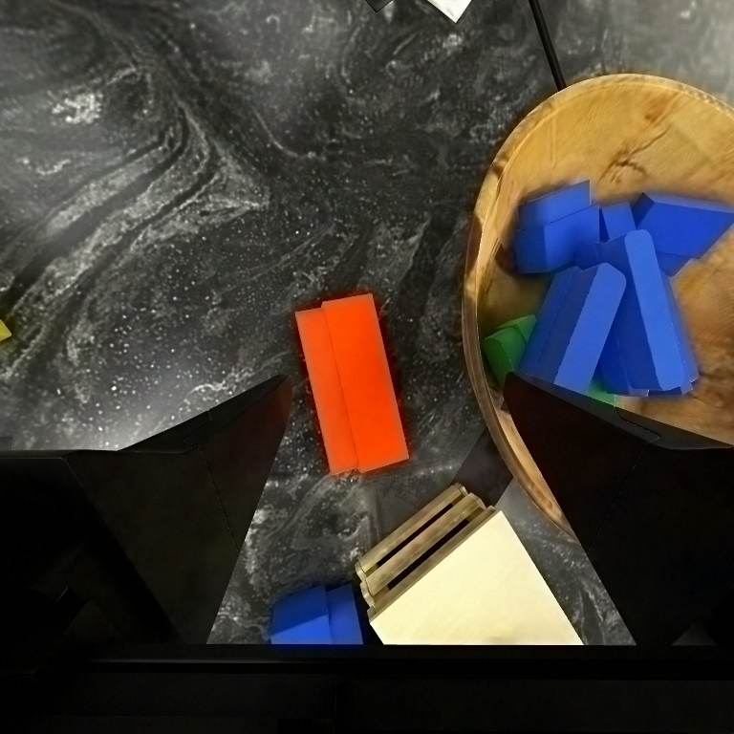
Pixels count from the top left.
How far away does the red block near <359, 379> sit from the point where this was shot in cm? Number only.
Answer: 21.0
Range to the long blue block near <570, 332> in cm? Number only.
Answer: 20.2
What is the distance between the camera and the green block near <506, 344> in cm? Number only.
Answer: 23.4
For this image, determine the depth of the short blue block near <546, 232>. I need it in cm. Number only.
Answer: 23.6
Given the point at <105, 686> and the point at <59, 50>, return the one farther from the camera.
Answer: point at <59, 50>
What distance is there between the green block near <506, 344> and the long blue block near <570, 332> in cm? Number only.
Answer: 4.4
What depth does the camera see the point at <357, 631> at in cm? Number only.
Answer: 20.3
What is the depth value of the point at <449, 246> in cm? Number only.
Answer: 26.7
